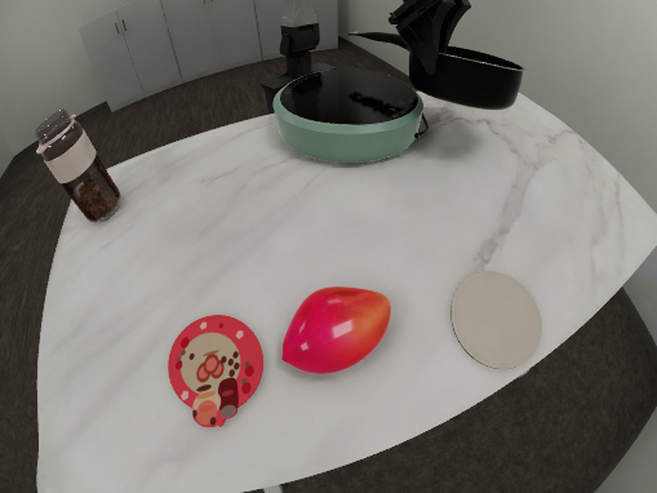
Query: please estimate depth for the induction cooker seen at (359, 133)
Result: 403 millimeters.
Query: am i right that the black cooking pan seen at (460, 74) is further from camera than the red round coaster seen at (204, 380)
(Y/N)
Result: Y.
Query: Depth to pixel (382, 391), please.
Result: 261 millimeters.
